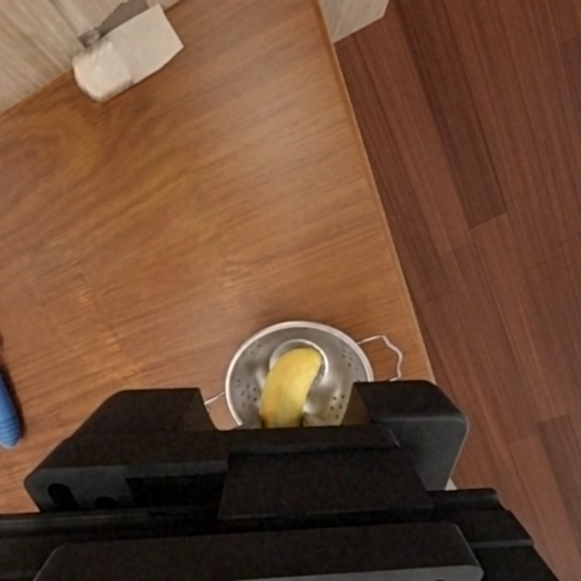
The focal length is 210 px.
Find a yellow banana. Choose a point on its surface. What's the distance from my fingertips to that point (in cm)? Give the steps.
Where the fingertips would meet: pixel (280, 417), depth ≈ 14.4 cm
Yellow banana: pixel (289, 388), depth ≈ 13.2 cm
Ahead = object depth − fingertip depth = 13.2 − 14.4 = -1.2 cm
Right of the fingertips ≈ 0.6 cm
Down from the fingertips ≈ -2.6 cm
Total distance = √(ahead² + right² + down²) = √((-1.2)² + 0.6² + (-2.6)²) = 2.9 cm
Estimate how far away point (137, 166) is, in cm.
15.3
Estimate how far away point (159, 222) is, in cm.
16.0
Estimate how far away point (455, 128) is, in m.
0.657
